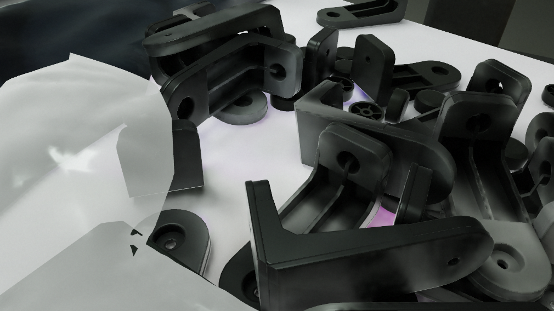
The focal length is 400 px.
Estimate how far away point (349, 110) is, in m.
0.254
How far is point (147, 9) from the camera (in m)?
0.357
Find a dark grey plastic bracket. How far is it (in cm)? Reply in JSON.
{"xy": [335, 17], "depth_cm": 37.6}
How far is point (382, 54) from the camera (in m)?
0.252
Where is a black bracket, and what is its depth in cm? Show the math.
Position in the image: (446, 257)
Endpoints: (252, 252), (476, 218)
Apparent span = sqrt((476 - 252)**2 + (252 - 218)**2) = 227 px
Physical span ~ 7.8 cm
Depth = focal length * physical span / apparent span = 400 * 7.8 / 227 = 13.7 cm
